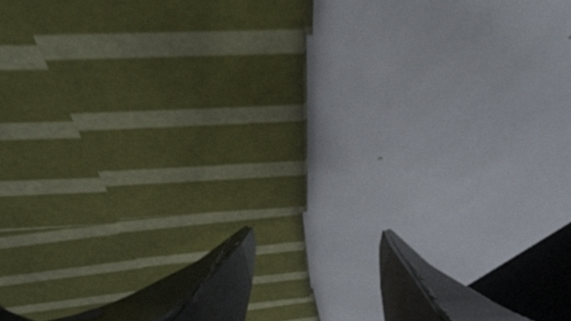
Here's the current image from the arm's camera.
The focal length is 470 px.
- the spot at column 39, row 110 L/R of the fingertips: Left.
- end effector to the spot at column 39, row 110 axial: 20 millimeters.
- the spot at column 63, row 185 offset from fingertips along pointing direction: 19 millimeters.
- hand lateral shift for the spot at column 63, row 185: 89 millimeters left.
